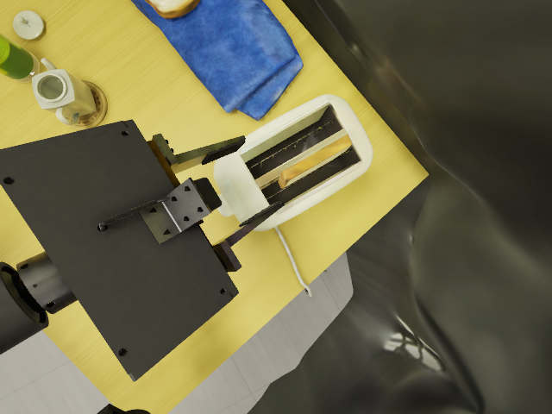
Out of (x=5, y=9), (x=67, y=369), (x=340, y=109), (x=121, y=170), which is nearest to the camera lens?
(x=121, y=170)

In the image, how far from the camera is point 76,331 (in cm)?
49.4

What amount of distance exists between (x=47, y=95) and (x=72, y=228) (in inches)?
18.52

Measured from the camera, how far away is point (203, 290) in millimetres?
180

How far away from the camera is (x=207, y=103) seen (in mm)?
507

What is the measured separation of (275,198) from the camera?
1.369ft

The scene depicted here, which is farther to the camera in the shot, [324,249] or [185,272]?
[324,249]

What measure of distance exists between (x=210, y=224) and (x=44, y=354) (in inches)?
54.92

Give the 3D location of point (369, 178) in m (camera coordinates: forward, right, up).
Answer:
(0.527, 0.200, 0.062)

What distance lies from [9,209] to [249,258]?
0.482 m

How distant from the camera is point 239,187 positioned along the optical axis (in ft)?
1.136

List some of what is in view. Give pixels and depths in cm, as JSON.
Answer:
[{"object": "bread slice", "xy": [330, 150], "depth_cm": 32.2}, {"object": "blue folded towel", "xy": [248, 68], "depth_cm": 48.1}, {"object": "teapot lid", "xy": [32, 23], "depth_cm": 47.6}, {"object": "white toaster cord", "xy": [310, 292], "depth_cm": 50.9}]

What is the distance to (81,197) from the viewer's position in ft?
0.510

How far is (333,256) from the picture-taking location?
52.3cm

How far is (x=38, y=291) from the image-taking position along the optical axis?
137mm

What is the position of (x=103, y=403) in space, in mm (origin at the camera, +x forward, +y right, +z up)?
(1220, -856, -972)

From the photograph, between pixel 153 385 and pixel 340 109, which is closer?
pixel 340 109

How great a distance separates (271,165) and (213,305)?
278mm
